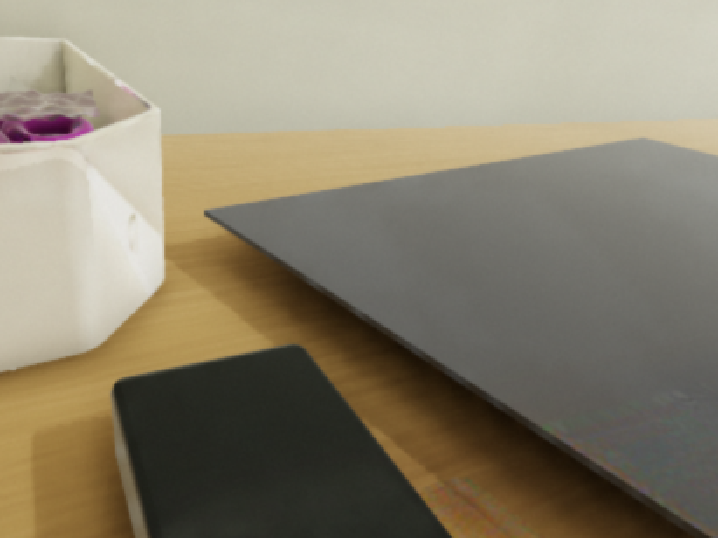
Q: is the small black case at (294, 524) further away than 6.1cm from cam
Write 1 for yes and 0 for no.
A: 1
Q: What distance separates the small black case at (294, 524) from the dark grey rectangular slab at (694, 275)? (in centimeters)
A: about 17.1cm
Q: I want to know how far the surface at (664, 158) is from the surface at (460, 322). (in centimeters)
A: about 27.2cm
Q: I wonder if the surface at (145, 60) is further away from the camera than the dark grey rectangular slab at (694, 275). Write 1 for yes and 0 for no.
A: 1
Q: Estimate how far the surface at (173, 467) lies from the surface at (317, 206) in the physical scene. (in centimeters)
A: about 13.4cm
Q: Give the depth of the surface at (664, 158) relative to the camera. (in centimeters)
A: about 35.9cm
